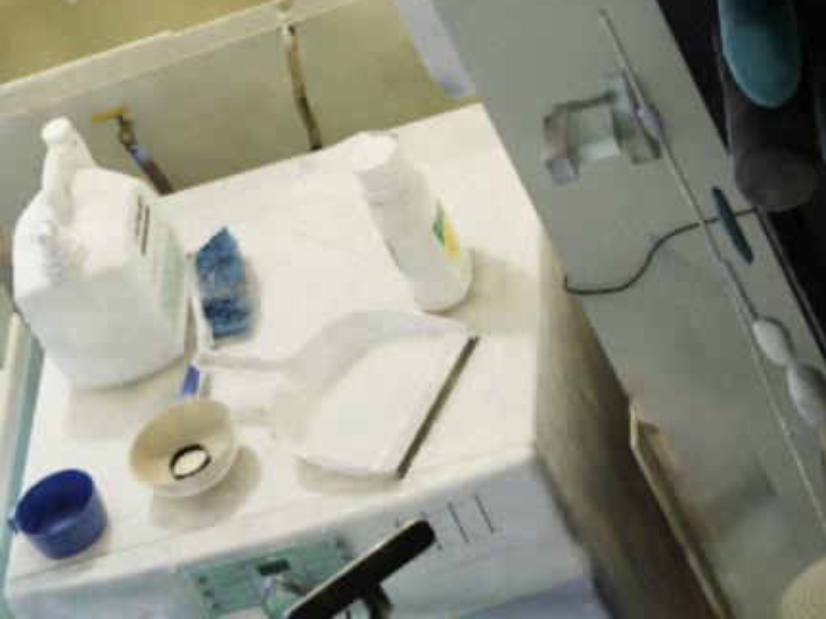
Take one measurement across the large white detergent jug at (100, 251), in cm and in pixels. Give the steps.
Physical size ≈ 27.1 cm
Opposite edges: (100, 169), (100, 387)
Size in the image = 387 − 169 = 218 px
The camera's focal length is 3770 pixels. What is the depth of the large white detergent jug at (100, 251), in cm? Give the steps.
Distance = focal length × physical size / size in the image = 3770 × 27.1 / 218 = 468.7 cm
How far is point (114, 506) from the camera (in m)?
4.525
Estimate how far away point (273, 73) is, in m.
5.157
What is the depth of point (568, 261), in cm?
416.5
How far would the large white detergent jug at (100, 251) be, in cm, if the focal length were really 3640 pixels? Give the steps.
Distance = focal length × physical size / size in the image = 3640 × 27.1 / 218 = 452.5 cm
